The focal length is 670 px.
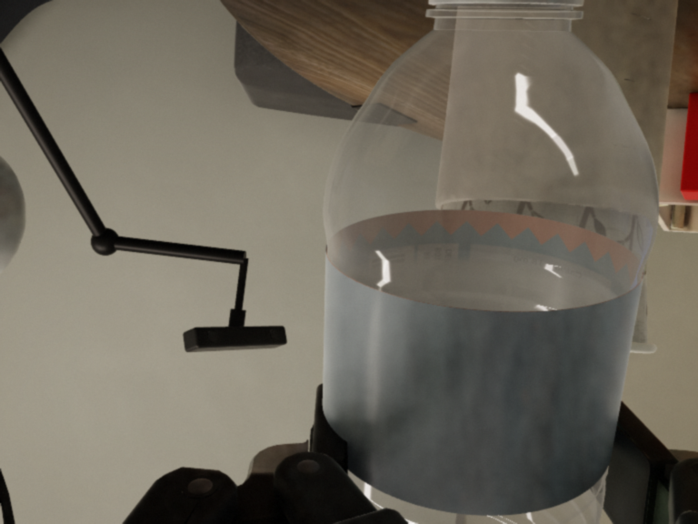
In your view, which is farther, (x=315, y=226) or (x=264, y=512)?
(x=315, y=226)

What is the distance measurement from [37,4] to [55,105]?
0.820ft

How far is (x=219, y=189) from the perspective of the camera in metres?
1.727

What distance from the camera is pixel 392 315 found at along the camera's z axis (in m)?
0.118

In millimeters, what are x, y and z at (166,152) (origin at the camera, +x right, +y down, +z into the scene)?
(-468, -281, 1732)

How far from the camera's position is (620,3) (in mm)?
217

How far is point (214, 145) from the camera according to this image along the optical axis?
1.732 meters

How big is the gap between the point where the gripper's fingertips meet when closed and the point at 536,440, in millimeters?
53

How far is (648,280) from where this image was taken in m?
1.714

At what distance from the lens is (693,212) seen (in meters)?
0.529

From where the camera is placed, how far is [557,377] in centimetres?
11.6

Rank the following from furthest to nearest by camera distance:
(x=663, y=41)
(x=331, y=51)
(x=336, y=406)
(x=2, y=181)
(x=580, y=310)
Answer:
(x=2, y=181), (x=331, y=51), (x=663, y=41), (x=336, y=406), (x=580, y=310)

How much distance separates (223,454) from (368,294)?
1674mm

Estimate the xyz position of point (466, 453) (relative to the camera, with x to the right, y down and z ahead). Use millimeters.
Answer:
(21, 34, 120)

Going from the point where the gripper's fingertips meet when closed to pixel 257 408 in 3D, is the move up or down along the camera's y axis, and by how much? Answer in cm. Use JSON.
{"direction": "down", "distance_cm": 32.9}

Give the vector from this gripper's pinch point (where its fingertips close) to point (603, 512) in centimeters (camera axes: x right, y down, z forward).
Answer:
(61.0, 58.8, 151.4)

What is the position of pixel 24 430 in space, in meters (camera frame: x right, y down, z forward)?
(-0.817, 0.425, 1.699)

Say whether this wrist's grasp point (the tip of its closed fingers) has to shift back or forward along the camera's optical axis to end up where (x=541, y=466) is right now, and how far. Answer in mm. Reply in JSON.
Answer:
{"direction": "back", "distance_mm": 50}

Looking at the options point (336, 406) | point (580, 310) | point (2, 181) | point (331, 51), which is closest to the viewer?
point (580, 310)

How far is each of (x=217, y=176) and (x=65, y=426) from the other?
0.738 metres

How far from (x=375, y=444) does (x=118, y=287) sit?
169.5cm

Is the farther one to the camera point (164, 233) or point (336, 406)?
point (164, 233)

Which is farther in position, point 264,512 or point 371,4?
point 371,4

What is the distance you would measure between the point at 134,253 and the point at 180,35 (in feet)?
1.893

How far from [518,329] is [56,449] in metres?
1.819

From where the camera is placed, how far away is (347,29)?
1.192ft

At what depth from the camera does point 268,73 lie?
1.530 meters
